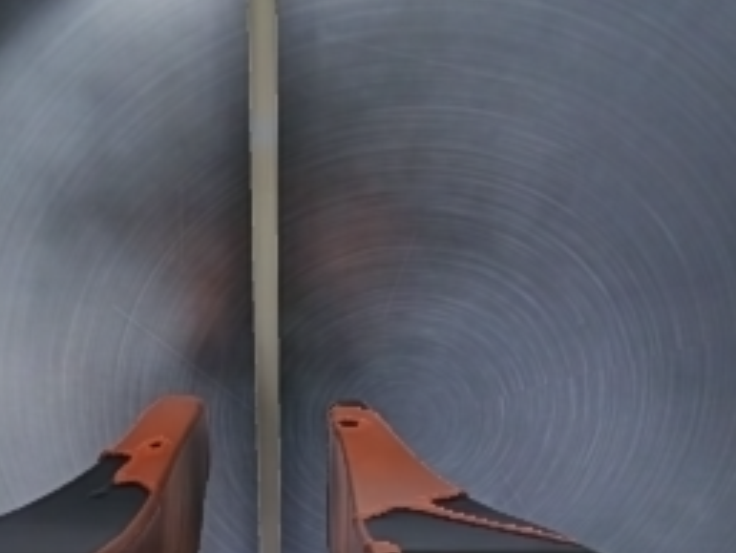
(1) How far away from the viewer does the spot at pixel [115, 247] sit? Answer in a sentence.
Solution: The spot at pixel [115, 247] has a depth from the camera of 0.149 m.
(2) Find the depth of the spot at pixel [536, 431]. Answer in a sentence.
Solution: From where the picture was taken, the spot at pixel [536, 431] is about 0.171 m away.
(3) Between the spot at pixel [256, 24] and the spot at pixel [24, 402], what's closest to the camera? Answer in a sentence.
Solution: Measured from the camera, the closer of the spot at pixel [256, 24] and the spot at pixel [24, 402] is the spot at pixel [256, 24].
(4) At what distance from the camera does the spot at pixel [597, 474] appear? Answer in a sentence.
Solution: The spot at pixel [597, 474] appears at a camera distance of 0.177 m.
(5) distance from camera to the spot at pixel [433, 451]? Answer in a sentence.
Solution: From where the picture was taken, the spot at pixel [433, 451] is about 0.171 m away.
